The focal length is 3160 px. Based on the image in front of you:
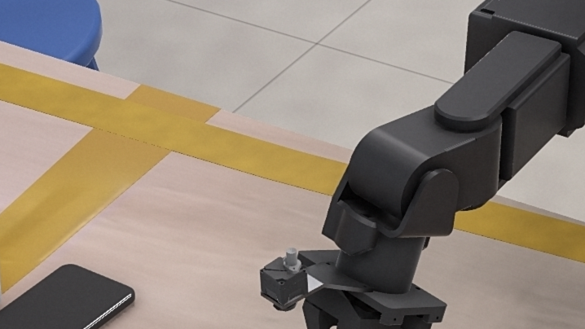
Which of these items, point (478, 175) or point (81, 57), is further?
point (81, 57)

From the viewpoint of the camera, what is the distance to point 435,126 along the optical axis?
7.470 ft

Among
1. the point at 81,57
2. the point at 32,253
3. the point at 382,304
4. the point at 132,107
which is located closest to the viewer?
the point at 382,304

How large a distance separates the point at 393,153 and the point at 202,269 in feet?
1.144

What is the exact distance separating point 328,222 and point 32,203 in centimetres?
43.3

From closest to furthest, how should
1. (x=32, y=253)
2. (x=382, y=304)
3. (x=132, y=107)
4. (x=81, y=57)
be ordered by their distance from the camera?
(x=382, y=304) < (x=32, y=253) < (x=132, y=107) < (x=81, y=57)

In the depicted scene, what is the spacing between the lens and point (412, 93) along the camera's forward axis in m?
4.201

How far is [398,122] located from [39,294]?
38.7 centimetres

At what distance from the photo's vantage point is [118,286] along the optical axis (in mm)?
2520

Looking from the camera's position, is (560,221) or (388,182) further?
(560,221)

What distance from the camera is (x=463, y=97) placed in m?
2.293

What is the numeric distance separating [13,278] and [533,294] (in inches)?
16.49

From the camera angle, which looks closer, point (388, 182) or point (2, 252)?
point (388, 182)

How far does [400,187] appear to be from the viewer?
7.328ft

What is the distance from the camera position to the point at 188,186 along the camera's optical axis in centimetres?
265.8

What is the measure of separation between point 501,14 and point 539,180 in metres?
1.621

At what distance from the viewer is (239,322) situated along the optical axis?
248.8 centimetres

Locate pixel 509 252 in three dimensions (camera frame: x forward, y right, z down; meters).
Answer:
(2.558, 0.176, 0.071)

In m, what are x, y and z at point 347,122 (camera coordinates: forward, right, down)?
(4.144, 0.072, -0.055)

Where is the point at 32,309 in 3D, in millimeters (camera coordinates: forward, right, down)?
(2497, -205, 114)

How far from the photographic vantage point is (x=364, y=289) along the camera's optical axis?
2.254m

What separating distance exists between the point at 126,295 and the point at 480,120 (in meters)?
0.383

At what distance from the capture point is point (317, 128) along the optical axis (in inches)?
162.78
